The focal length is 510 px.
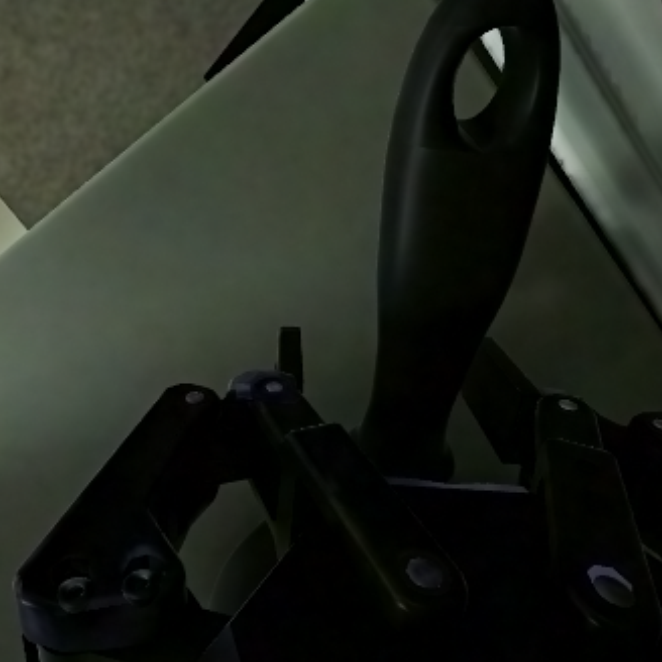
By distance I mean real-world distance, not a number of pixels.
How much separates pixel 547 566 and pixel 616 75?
0.187 m

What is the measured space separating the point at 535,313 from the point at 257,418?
0.142 metres

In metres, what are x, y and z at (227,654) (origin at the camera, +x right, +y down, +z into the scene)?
(-0.014, 0.041, 0.069)

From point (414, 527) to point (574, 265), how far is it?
0.533ft

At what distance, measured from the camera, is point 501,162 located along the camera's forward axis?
99 mm

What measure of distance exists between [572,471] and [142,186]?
0.167m

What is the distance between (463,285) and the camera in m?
0.113

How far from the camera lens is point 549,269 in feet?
0.691

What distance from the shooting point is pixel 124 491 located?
8.7cm

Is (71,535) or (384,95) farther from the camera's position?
(384,95)

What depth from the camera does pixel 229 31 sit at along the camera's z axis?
0.967 m

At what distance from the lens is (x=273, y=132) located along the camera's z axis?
0.608 ft

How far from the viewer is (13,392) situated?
20.4cm

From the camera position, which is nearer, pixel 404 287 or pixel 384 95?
pixel 404 287

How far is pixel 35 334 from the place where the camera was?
0.198 m

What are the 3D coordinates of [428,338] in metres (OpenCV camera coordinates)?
(0.022, 0.000, 0.122)

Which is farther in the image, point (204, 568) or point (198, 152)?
point (204, 568)

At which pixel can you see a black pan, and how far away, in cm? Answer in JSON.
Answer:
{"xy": [430, 198], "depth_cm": 10.2}
